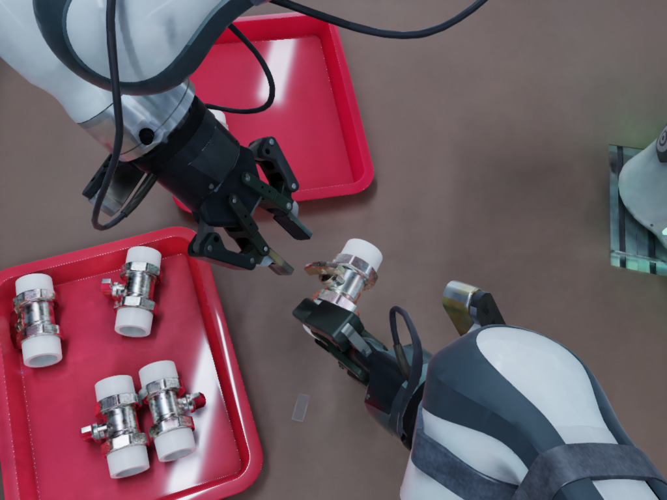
[INFO] the spot at x=70, y=270 depth (from camera) (inches): 33
[INFO] lens-to-pipe fitting at x=137, y=278 distance (inches): 32
[INFO] depth at the spot at x=649, y=494 (inches): 12
[INFO] camera proximity the spot at x=383, y=97 vs the spot at x=216, y=343: spot at x=216, y=343
[INFO] the spot at x=502, y=155 distance from viewpoint (inches): 39
[INFO] further back: the spot at x=491, y=303 or the spot at x=475, y=230: spot at x=475, y=230
[INFO] true distance the pipe fitting at x=137, y=278 to the spot at x=491, y=303 (inches): 18
